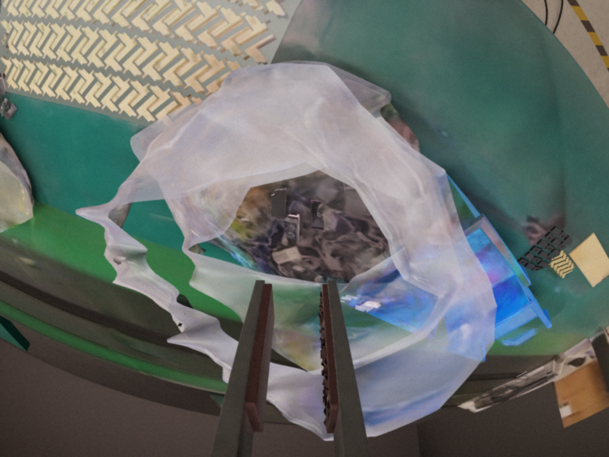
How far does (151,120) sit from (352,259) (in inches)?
7.29

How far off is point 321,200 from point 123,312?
45.6 cm

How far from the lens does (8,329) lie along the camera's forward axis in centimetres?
66.5

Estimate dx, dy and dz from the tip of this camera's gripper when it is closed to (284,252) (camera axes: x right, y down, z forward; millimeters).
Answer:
(-11, -12, 95)

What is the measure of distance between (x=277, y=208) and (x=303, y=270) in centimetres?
6.2

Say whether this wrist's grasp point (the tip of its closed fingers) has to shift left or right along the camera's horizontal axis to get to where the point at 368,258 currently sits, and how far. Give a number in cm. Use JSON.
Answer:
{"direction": "right", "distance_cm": 5.0}

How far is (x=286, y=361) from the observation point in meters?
0.57

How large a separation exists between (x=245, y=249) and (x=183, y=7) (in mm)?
184

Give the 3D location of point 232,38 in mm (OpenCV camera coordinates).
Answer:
(-45, -120, 160)

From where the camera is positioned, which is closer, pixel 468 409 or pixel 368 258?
pixel 368 258

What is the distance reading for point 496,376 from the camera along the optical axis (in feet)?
2.71

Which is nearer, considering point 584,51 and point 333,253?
point 333,253

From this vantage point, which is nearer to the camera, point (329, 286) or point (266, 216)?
point (329, 286)

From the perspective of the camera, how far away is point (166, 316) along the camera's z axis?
451 mm

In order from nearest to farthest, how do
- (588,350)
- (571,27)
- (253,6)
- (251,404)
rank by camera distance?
(251,404), (253,6), (571,27), (588,350)

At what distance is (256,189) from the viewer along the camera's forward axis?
18.1 cm

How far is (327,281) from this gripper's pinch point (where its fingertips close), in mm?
16

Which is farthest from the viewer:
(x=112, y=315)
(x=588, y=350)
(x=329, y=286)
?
(x=588, y=350)

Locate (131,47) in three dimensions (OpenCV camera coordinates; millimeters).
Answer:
(-118, -124, 156)

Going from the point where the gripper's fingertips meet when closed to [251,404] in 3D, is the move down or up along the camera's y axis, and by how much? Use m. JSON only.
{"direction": "down", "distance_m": 0.017}

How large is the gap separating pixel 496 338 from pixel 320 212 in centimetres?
41.9

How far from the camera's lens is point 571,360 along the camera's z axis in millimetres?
902

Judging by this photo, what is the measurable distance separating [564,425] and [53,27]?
6.399 ft

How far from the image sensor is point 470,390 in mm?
902

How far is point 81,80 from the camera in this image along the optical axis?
16.6 cm

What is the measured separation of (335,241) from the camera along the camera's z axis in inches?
8.01

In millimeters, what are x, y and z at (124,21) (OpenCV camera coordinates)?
(-121, -138, 142)
